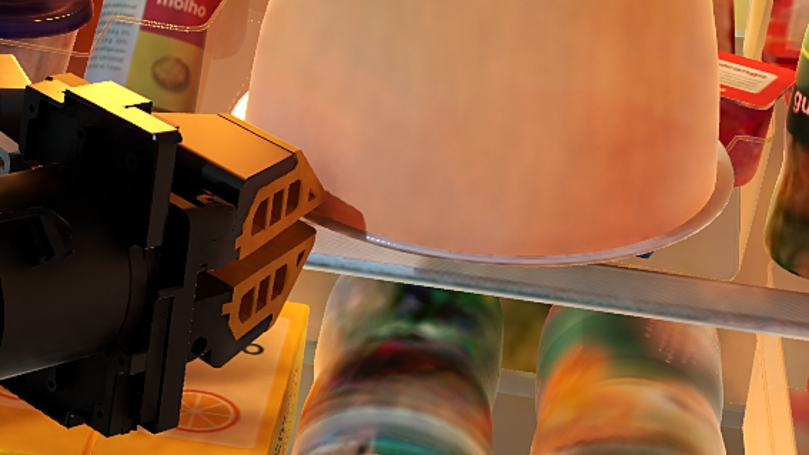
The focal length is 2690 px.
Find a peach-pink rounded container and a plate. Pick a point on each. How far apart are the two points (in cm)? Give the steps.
Peach-pink rounded container: at (568, 47), depth ~ 82.4 cm
Plate: at (726, 179), depth ~ 90.6 cm
Offset in the image plane ~ 7.2 cm
Depth offset = 90.6 - 82.4 = 8.2 cm
Straight-line distance = sqrt(offset in the image plane**2 + depth offset**2) = sqrt(7.2**2 + 8.2**2) = 10.9 cm
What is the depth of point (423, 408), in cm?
117.0
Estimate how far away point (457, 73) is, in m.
0.824
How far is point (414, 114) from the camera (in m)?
0.829
